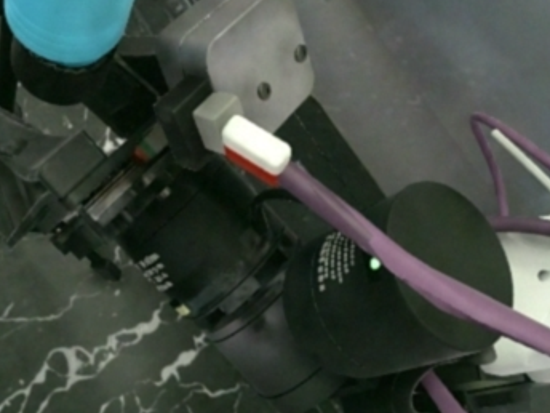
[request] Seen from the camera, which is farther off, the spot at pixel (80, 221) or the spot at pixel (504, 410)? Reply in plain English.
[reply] Of the spot at pixel (80, 221) and the spot at pixel (504, 410), the one with the larger depth is the spot at pixel (504, 410).
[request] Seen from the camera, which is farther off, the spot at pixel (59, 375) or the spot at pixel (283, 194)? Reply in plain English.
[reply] Of the spot at pixel (59, 375) and the spot at pixel (283, 194), the one with the larger depth is the spot at pixel (59, 375).
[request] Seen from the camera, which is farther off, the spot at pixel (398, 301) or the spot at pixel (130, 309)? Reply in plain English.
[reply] Of the spot at pixel (398, 301) and the spot at pixel (130, 309), the one with the larger depth is the spot at pixel (130, 309).
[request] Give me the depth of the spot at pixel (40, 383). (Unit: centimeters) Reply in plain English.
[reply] The distance between the lens and the spot at pixel (40, 383) is 46.2 cm.
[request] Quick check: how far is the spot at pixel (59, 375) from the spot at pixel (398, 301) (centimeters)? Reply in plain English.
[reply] From the spot at pixel (59, 375) to the spot at pixel (398, 301) it is 30.7 cm.
